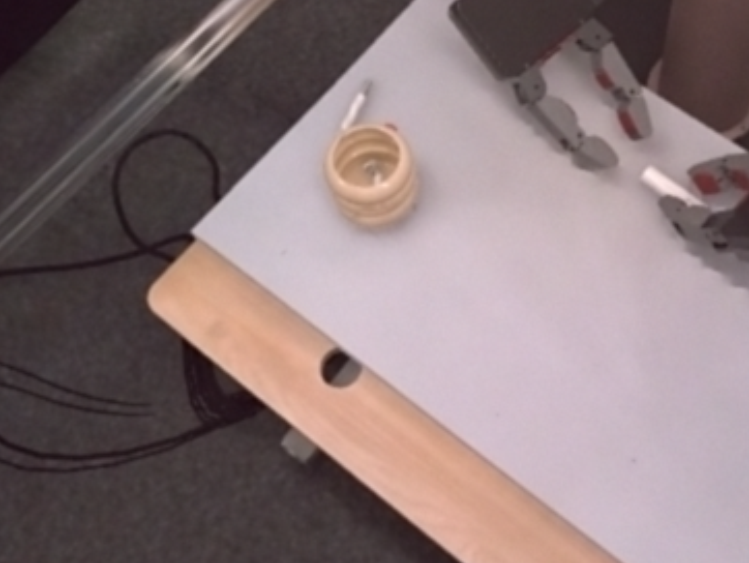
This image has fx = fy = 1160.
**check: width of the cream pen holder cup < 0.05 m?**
No

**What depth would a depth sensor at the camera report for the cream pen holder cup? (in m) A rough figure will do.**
1.3

